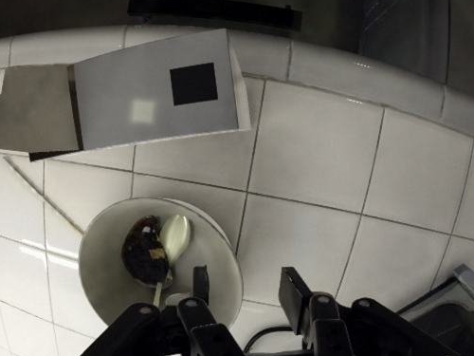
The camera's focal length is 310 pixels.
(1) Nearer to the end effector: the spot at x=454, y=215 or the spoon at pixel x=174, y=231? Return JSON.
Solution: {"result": "spoon at pixel x=174, y=231"}
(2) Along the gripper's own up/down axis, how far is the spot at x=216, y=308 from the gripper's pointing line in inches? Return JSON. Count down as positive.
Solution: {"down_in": 3}
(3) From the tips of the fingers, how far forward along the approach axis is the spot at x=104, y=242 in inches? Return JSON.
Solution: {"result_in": 4}
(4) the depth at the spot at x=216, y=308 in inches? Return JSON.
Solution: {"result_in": 11}
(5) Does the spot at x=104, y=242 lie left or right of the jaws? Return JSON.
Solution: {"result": "left"}
